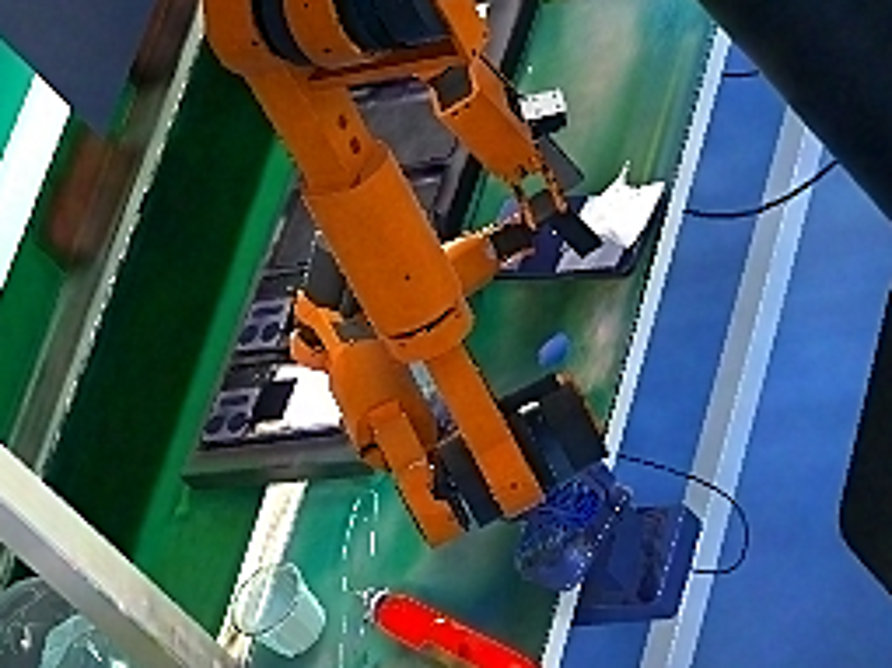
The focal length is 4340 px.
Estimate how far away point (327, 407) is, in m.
3.52
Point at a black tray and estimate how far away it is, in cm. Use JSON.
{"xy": [225, 473], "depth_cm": 354.5}
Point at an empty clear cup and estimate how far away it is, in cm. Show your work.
Position in the image: (288, 624)
Opposite edges: (248, 580), (310, 643)
Apparent size = √((310 - 248)² + (643 - 580)²) = 88 px
Actual size ≈ 7.2 cm
Depth = focal length × actual size / apparent size = 4340 × 7.2 / 88 = 355.1 cm
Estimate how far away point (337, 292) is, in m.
3.20
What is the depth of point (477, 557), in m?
3.33
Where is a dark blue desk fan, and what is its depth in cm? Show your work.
Position in the image: (631, 561)
Opposite edges: (584, 625), (636, 507)
Apparent size = √((636 - 584)² + (625 - 507)²) = 129 px
Actual size ≈ 9.8 cm
Depth = focal length × actual size / apparent size = 4340 × 9.8 / 129 = 329.7 cm
